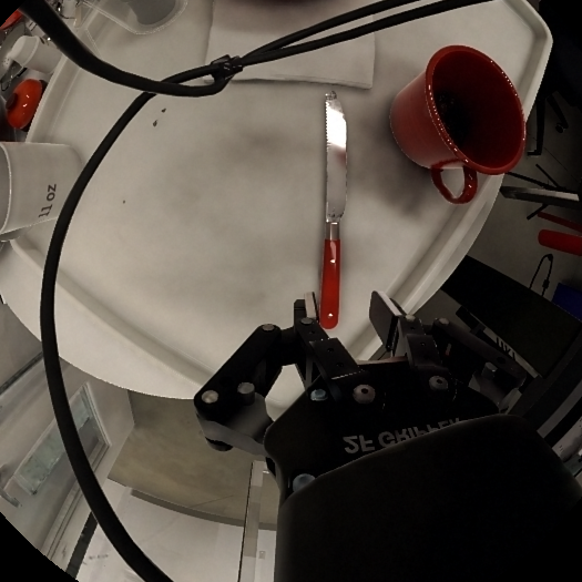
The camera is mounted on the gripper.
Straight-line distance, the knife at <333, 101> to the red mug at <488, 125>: 0.13 meters.
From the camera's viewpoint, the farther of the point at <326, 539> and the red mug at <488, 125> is the red mug at <488, 125>.
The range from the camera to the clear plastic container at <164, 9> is 0.10 meters.
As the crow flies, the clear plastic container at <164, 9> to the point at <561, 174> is 1.85 meters.
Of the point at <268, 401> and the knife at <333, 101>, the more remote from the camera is the point at <268, 401>.
